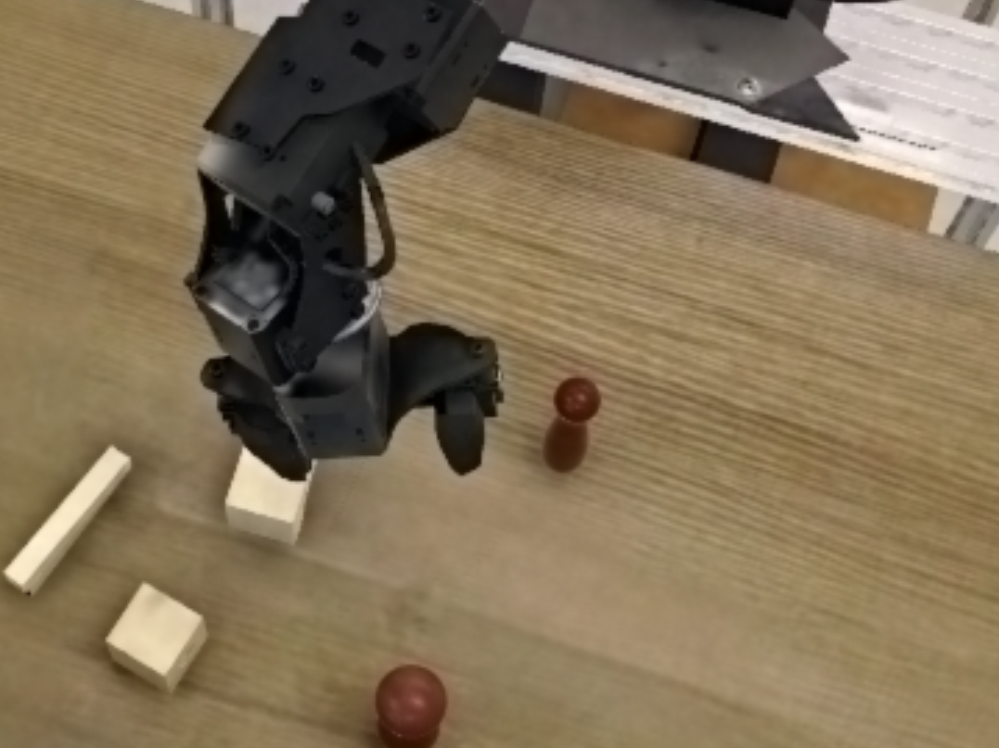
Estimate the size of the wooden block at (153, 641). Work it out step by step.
Physical size ~ 3.5 cm
Edges: (134, 672), (178, 603)
Size in the image = sqrt((178 - 134)**2 + (672 - 603)**2) = 82 px
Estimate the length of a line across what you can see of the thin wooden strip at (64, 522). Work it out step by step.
Physical size ~ 6.9 cm
Edges: (13, 583), (122, 455)
Size in the image = sqrt((122 - 13)**2 + (583 - 455)**2) = 168 px
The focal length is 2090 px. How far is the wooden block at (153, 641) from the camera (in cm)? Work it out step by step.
Distance from the camera = focal length * physical size / size in the image = 2090 * 3.5 / 82 = 89.2 cm
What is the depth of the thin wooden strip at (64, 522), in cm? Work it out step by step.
Distance from the camera = focal length * physical size / size in the image = 2090 * 6.9 / 168 = 85.8 cm
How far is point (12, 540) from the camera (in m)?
0.874
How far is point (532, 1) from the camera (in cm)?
97.5
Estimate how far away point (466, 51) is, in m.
0.595
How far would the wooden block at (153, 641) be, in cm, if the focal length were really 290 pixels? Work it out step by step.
Distance from the camera = focal length * physical size / size in the image = 290 * 3.5 / 82 = 12.4 cm
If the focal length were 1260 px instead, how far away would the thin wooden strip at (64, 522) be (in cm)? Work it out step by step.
Distance from the camera = focal length * physical size / size in the image = 1260 * 6.9 / 168 = 51.8 cm
